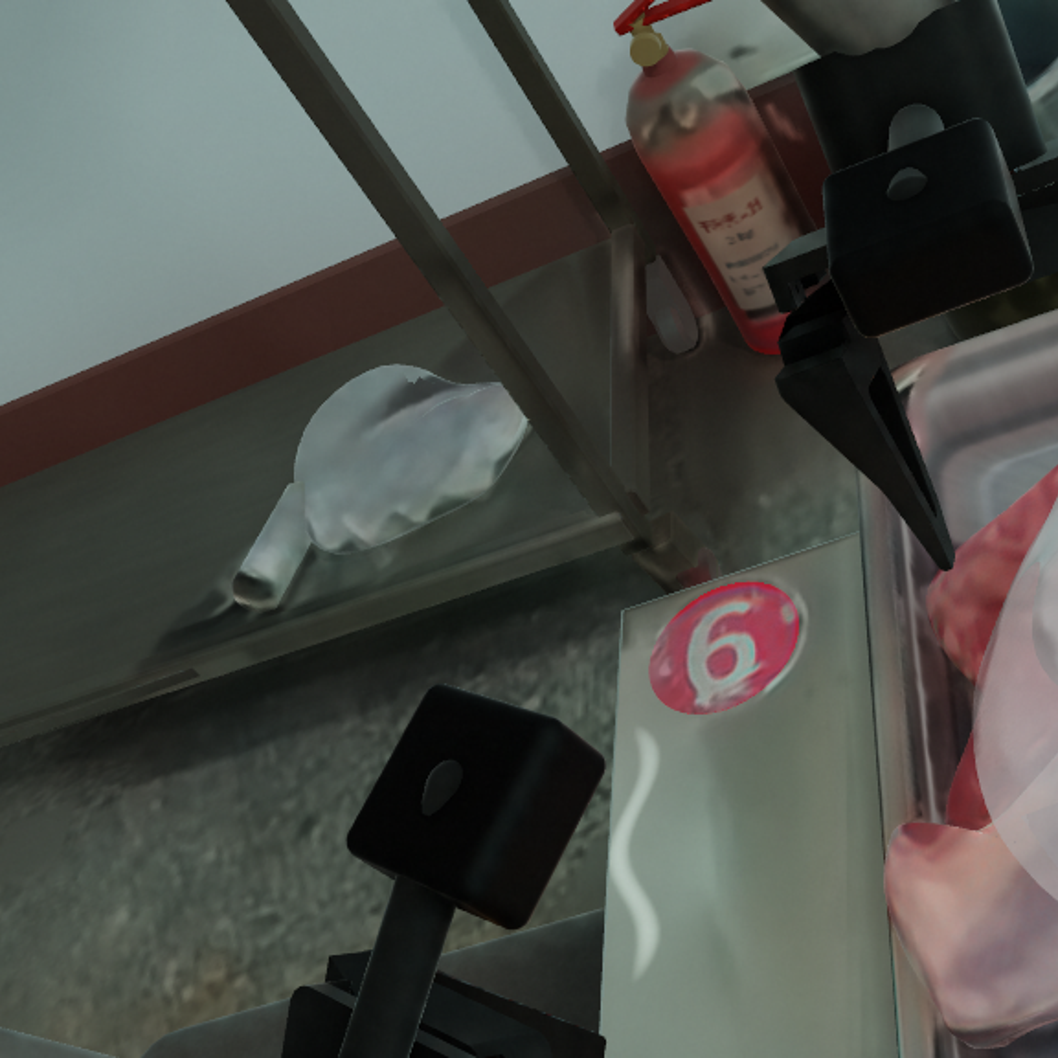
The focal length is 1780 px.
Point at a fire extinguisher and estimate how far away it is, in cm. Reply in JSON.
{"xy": [689, 160], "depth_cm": 150.3}
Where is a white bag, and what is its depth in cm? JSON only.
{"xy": [371, 480], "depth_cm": 149.7}
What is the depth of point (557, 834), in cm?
37.1
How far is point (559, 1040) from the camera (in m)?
0.473
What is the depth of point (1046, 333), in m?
0.774
